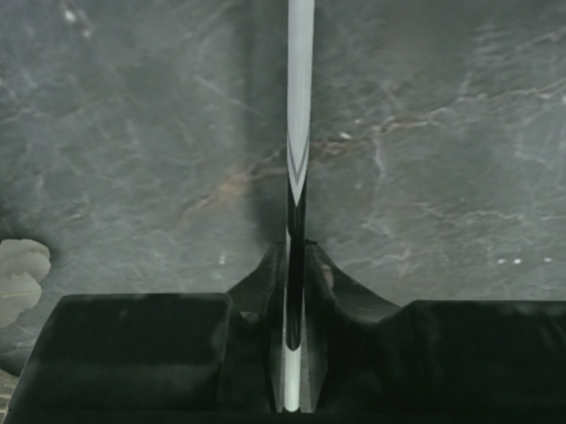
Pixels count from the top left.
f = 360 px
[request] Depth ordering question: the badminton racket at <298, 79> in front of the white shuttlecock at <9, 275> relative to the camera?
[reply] yes
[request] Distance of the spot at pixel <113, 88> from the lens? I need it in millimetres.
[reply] 133 mm
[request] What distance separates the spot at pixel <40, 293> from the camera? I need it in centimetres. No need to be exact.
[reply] 15 cm
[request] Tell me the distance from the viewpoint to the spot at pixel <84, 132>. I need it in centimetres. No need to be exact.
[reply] 14 cm
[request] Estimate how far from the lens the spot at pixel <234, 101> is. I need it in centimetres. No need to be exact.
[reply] 13 cm
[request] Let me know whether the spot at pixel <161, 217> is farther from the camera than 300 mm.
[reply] no
